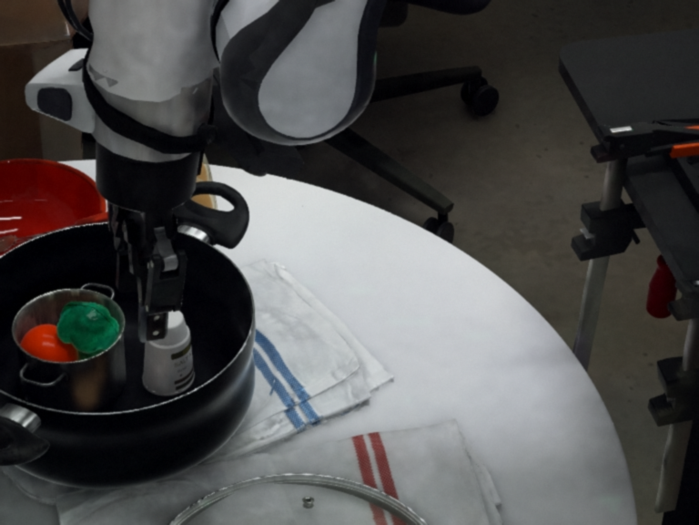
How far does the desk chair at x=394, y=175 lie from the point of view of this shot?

About 2.77 m.

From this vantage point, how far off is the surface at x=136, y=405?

About 1.51 m.

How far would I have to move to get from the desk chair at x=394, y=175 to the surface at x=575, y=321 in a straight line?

About 0.37 m.

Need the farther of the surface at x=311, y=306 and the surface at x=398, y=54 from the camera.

The surface at x=398, y=54.

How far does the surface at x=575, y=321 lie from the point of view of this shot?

About 2.66 m.

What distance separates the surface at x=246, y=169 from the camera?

About 1.26 m.

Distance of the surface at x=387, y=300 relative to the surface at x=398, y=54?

About 1.65 m.

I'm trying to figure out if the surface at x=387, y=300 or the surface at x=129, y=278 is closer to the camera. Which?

The surface at x=129, y=278.

